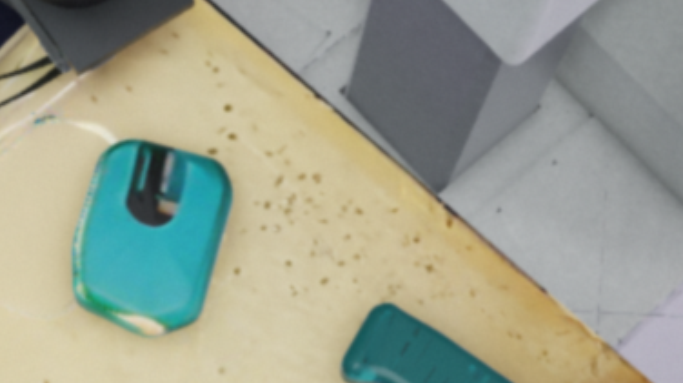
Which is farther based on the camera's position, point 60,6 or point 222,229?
point 222,229

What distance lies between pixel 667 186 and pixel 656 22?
17.2cm

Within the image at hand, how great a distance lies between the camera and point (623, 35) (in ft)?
4.485

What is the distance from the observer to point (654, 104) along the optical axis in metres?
1.381

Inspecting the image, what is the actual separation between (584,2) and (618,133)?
34.4cm

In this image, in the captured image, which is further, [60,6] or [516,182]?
[516,182]

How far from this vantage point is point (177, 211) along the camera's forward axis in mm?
867

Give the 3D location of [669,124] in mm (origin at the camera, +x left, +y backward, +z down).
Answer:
(-260, -1384, -53)

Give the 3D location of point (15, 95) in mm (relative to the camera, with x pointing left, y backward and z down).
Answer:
(168, -896, -49)

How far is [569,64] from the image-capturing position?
1.450m

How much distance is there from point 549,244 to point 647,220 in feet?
0.285

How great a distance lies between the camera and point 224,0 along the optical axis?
148.0 centimetres

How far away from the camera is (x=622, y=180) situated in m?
1.459

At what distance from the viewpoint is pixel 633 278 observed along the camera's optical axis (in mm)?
1431

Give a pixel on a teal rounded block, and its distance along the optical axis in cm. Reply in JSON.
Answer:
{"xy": [157, 273], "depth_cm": 85.7}

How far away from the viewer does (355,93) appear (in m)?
1.438

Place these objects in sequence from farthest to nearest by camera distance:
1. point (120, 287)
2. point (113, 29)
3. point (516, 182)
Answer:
point (516, 182)
point (120, 287)
point (113, 29)
